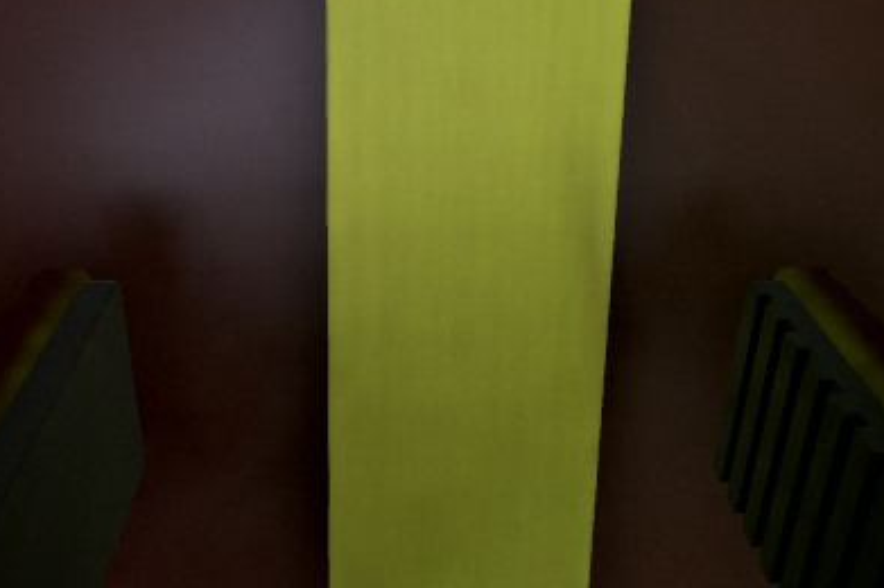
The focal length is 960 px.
depth to the spot at x=598, y=530 ... 12 cm.
depth to the spot at x=396, y=23 ... 9 cm.
claw alignment to the spot at x=396, y=23 ... Left: 0 cm / up: 3 cm.
shift to point the jaws at the spot at x=598, y=530 ... Right: 2 cm / down: 3 cm.
